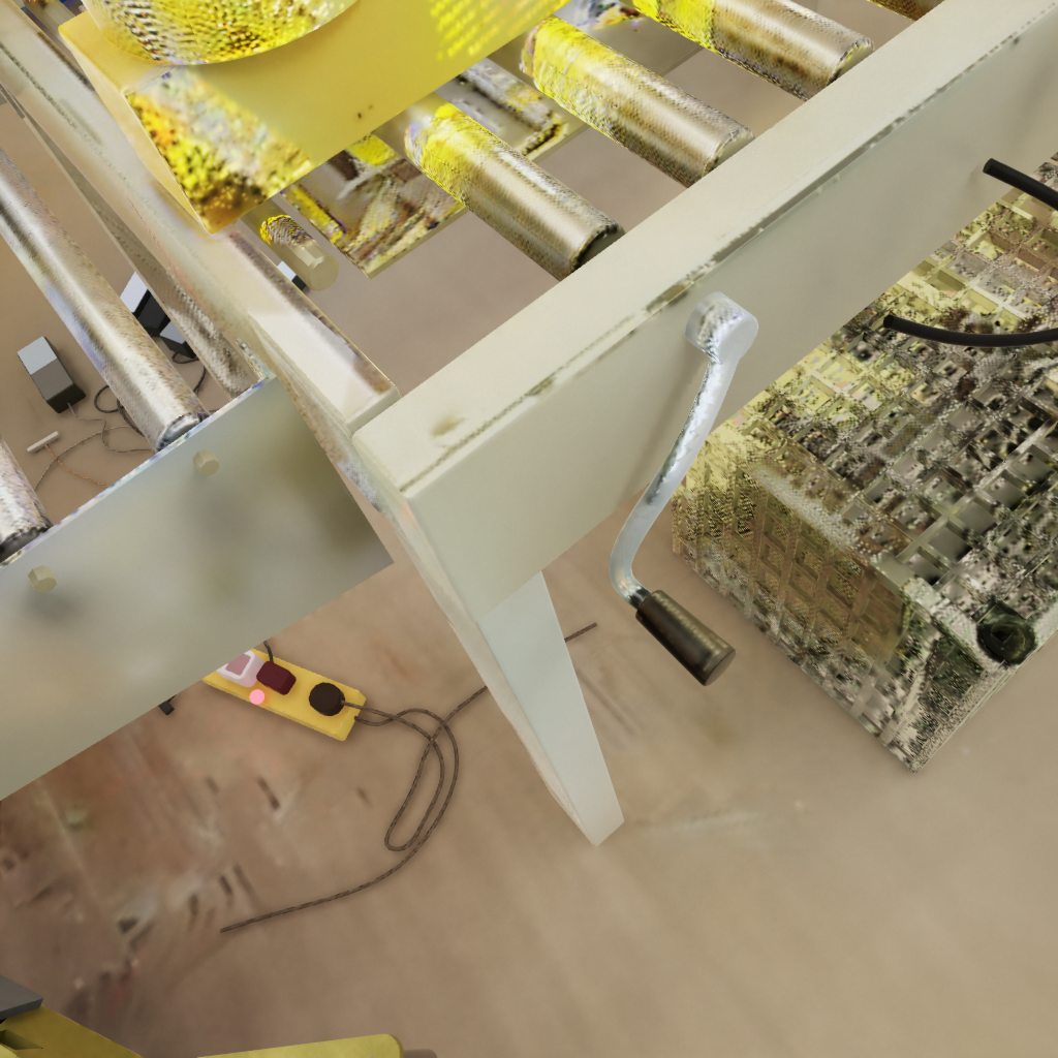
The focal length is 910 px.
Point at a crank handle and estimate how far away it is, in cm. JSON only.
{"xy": [667, 617], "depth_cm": 39.7}
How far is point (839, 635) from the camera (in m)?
0.85
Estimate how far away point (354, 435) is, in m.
0.32
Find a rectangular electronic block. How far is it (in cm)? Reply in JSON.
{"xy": [51, 365], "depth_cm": 131.6}
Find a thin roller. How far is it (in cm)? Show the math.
Pixel: (150, 370)
Edge pixels: (59, 315), (106, 280)
Apparent size = √((106 − 59)² + (315 − 280)²) = 59 px
Real size ≈ 2.5 cm
Distance from the camera = focal length × real size / apparent size = 910 × 2.5 / 59 = 38.6 cm
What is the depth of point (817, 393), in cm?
80.6
